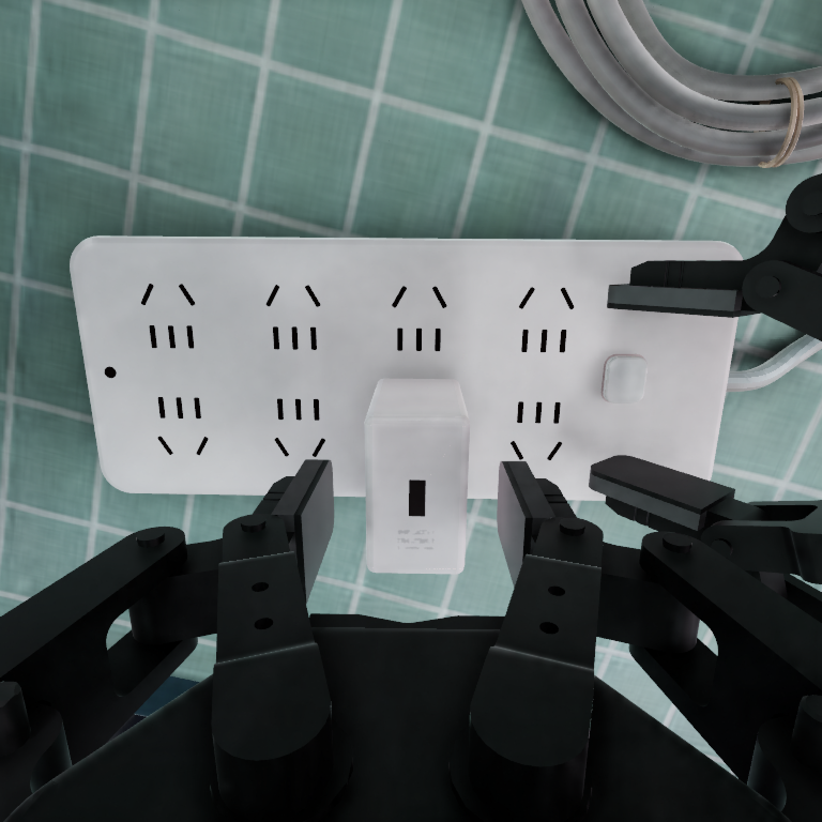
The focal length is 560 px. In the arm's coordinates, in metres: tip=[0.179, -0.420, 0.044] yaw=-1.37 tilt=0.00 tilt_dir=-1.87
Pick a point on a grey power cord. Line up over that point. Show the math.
Grey power cord: at (797, 354)
Spot straight below the gripper: (416, 443)
Gap right in the picture ≈ 0.141 m
Gap up in the picture ≈ 0.028 m
Picture right, in the arm's axes = (cos(yaw), sin(yaw)) = (cos(-1.37), sin(-1.37)) = (0.199, -0.980)
Picture up, in the arm's axes = (-sin(yaw), cos(yaw)) = (0.980, 0.199)
Move = gap right × picture right + gap up × picture up = 0.141 × (0.199, -0.980) + 0.028 × (0.980, 0.199) = (0.055, -0.133) m
New position = tip + move = (0.179, -0.420) + (0.055, -0.133) = (0.234, -0.553) m
Length of the move = √(0.055² + (-0.133)²) = 0.144 m
Lined up before moving (within 0.02 m)? 0.144 ≥ 0.02, so no
